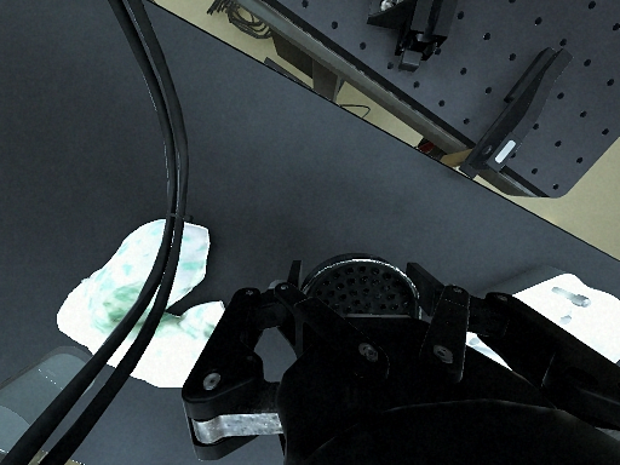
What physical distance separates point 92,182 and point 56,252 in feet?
0.36

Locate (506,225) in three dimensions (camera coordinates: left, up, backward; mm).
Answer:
(-220, 7, -218)

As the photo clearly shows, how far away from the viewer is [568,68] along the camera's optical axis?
0.17 meters

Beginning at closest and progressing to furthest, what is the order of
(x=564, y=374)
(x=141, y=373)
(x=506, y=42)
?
1. (x=564, y=374)
2. (x=506, y=42)
3. (x=141, y=373)

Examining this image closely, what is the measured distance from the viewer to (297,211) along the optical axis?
221 millimetres

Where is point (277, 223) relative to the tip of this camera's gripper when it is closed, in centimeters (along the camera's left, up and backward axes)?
(7.2, 3.9, -5.8)

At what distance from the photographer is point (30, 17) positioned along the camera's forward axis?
18.3 centimetres

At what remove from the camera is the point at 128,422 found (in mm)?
316

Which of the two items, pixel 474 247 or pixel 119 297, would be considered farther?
pixel 474 247

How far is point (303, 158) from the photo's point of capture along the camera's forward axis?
0.21 meters

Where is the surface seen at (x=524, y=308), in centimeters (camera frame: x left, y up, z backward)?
(-10.2, -3.6, -9.3)

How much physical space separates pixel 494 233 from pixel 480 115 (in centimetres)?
12.6

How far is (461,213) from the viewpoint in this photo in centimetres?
21.6

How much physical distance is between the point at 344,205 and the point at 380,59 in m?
0.14

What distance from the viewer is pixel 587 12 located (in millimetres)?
165

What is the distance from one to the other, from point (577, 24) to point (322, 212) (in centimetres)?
27.1

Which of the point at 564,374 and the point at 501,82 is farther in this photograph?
the point at 501,82

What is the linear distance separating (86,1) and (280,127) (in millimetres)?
204

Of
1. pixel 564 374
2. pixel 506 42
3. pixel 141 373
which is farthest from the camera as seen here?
pixel 141 373

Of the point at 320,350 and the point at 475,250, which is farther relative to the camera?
the point at 475,250

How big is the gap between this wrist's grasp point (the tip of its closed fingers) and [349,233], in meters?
0.07

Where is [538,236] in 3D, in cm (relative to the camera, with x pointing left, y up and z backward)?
(-25.8, -0.5, -22.0)

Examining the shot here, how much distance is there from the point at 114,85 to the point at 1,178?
0.589 ft

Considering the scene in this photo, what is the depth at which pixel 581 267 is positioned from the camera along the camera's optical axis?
0.23 m

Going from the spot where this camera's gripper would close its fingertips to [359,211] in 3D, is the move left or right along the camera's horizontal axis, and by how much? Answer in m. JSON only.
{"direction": "right", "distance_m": 0.020}

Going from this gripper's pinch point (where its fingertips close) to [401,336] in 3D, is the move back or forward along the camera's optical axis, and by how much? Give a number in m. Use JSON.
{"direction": "back", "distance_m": 0.087}

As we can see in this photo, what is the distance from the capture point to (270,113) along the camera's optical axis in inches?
7.74
